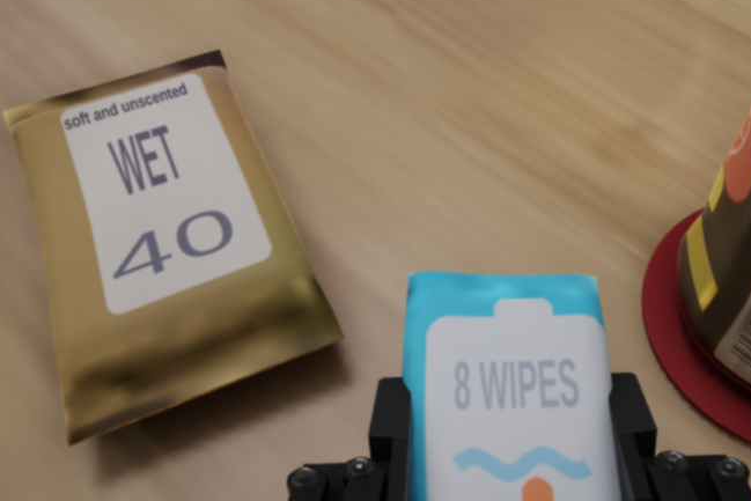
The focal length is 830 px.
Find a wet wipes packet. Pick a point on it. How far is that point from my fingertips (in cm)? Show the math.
Where the fingertips would meet: pixel (507, 410), depth: about 18.3 cm
Wet wipes packet: pixel (211, 236), depth: about 23.9 cm
Forward = object depth - fingertip depth = 23.9 - 18.3 = 5.6 cm
Right of the fingertips: about -8.1 cm
Down from the fingertips: about -3.7 cm
Straight-line distance = sqrt(forward^2 + right^2 + down^2) = sqrt(5.6^2 + (-8.1)^2 + (-3.7)^2) = 10.5 cm
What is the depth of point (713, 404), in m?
0.24
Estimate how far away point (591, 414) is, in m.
0.17
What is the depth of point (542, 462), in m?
0.16
